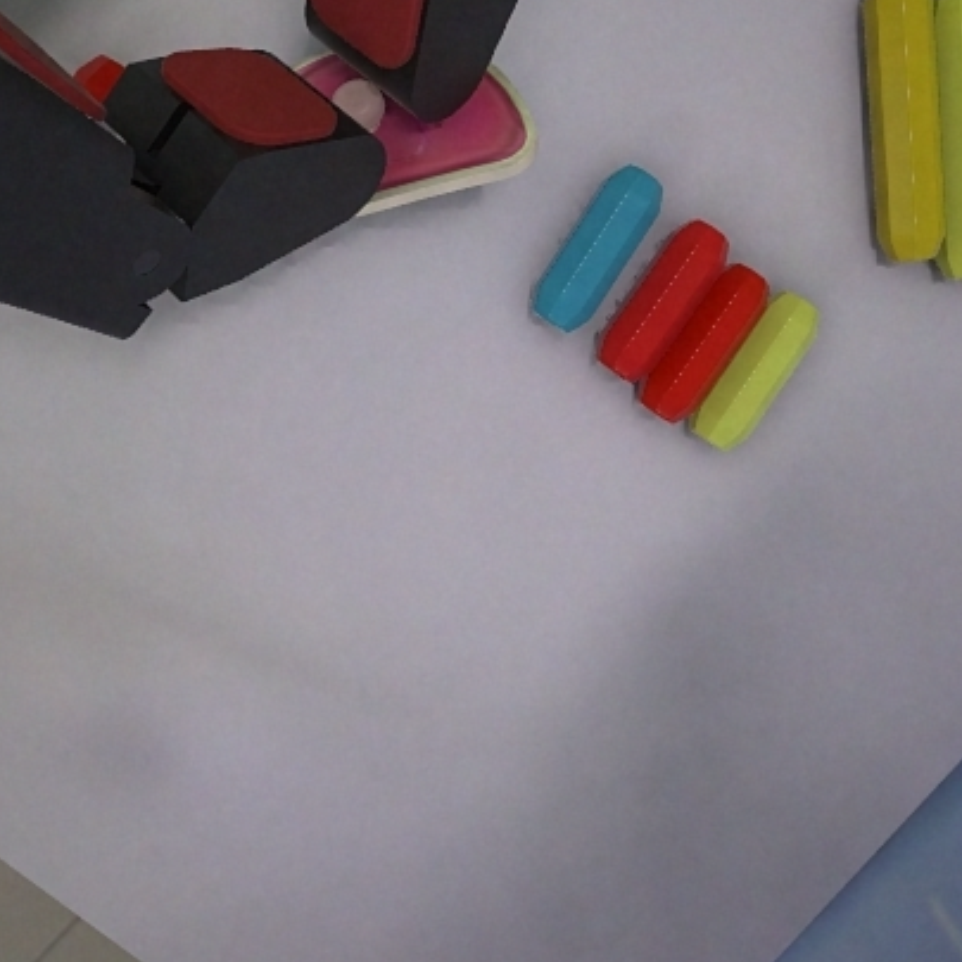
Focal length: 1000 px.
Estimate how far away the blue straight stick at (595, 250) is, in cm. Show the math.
Real size ≈ 5.1 cm
Edges: (549, 322), (646, 173)
Size in the image = √((646 − 549)² + (322 − 173)²) = 178 px
Distance from the camera = focal length × real size ÷ size in the image = 1000 × 5.1 ÷ 178 = 28.7 cm
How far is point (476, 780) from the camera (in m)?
0.322
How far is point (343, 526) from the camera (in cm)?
30.5
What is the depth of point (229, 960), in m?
0.317
